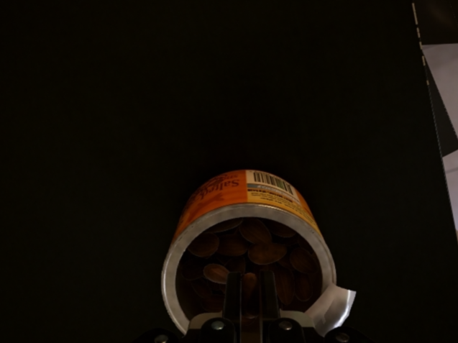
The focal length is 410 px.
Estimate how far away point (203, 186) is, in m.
0.239
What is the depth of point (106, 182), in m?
0.245
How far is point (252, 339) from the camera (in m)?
0.223
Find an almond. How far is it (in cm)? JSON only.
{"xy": [261, 257], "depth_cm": 21.9}
